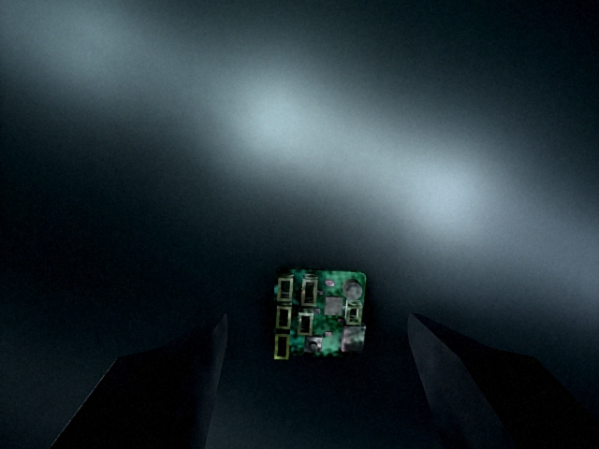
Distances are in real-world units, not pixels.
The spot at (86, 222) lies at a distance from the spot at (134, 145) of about 24 mm.
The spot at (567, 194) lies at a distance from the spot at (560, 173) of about 6 mm.
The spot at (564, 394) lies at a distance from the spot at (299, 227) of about 69 mm.
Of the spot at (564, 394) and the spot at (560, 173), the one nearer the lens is the spot at (564, 394).
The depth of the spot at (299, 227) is 118 mm.
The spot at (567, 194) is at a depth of 115 mm.
